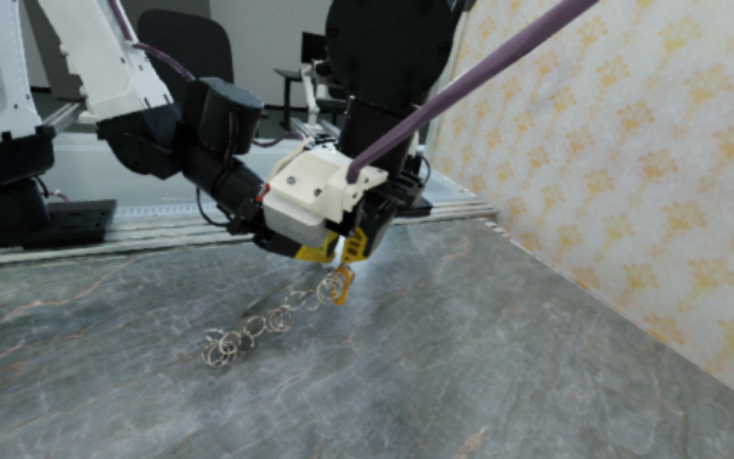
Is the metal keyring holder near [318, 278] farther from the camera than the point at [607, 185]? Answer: No.
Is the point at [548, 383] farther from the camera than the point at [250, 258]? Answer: No.
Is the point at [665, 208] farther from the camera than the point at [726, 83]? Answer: Yes.
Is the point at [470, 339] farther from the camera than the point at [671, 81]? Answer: No.
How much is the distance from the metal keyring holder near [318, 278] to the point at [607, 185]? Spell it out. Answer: Five hundred eighty-seven millimetres.
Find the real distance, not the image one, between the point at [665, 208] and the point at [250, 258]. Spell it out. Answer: Six hundred eighty-eight millimetres.
